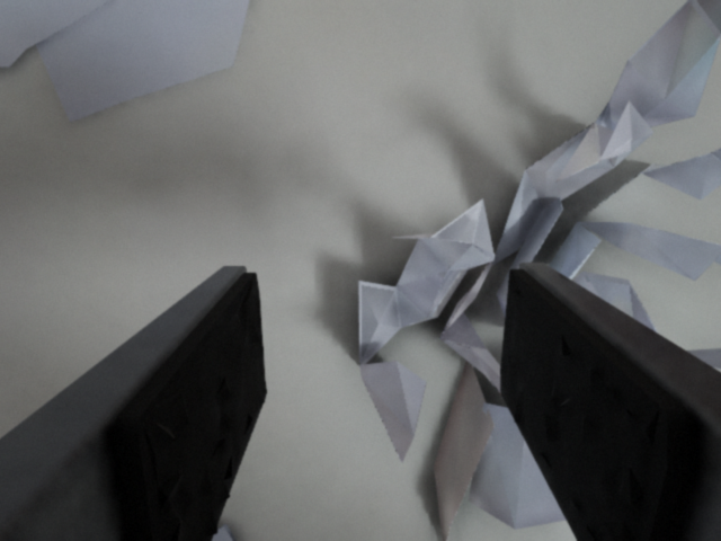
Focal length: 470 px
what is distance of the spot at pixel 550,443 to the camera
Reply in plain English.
The spot at pixel 550,443 sits 2.4 inches from the camera.
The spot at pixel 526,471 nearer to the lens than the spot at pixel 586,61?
yes
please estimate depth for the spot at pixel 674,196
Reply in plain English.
The photo places the spot at pixel 674,196 at a depth of 7.6 inches.
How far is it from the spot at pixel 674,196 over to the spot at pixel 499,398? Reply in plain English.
A string stretched from the spot at pixel 674,196 to the spot at pixel 499,398 would measure 4.3 inches.
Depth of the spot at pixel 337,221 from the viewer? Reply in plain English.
The range from the camera to the spot at pixel 337,221 is 7.7 inches.
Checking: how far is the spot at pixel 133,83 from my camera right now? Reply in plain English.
The distance from the camera to the spot at pixel 133,83 is 7.8 inches.
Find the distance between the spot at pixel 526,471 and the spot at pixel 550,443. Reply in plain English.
Measured in 3D, the distance from the spot at pixel 526,471 to the spot at pixel 550,443 is 4.2 inches.
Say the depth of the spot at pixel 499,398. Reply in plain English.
The spot at pixel 499,398 has a depth from the camera of 7.4 inches.
